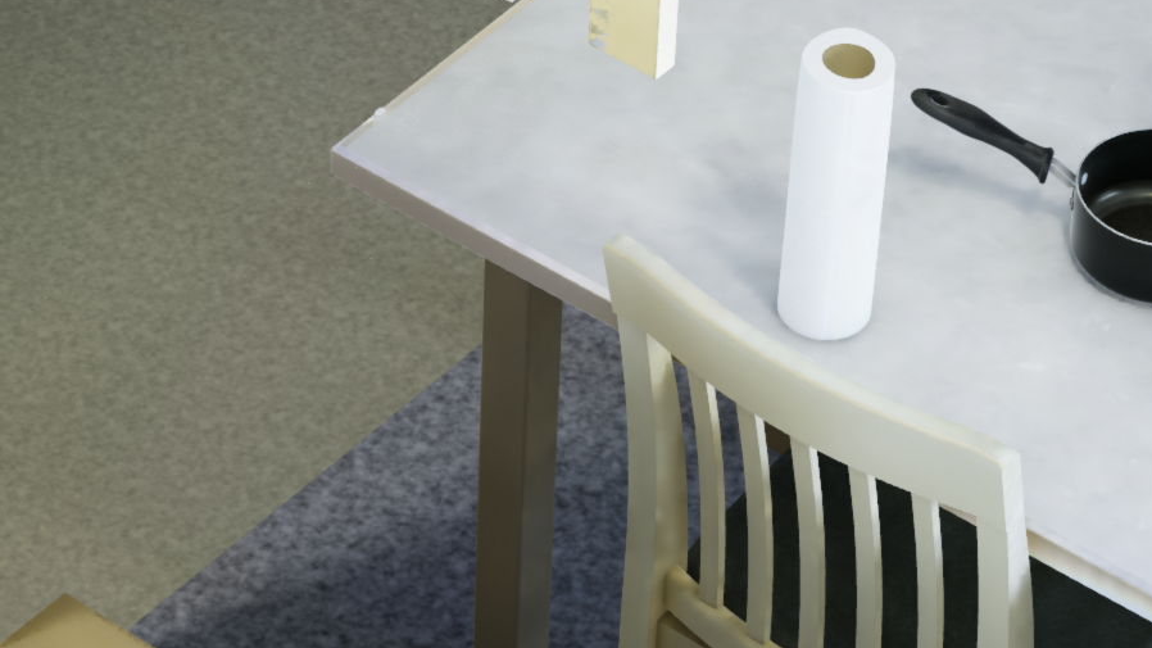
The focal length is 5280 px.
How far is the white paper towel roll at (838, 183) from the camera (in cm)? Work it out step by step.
True size ≈ 8.3 cm
Edges: (789, 179), (883, 188)
Apparent size = sqrt((883 - 789)^2 + (188 - 179)^2) = 94 px
Distance = focal length * true size / apparent size = 5280 * 8.3 / 94 = 466.2 cm
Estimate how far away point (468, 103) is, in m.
4.879
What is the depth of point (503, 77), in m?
4.908
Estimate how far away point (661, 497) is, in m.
4.780
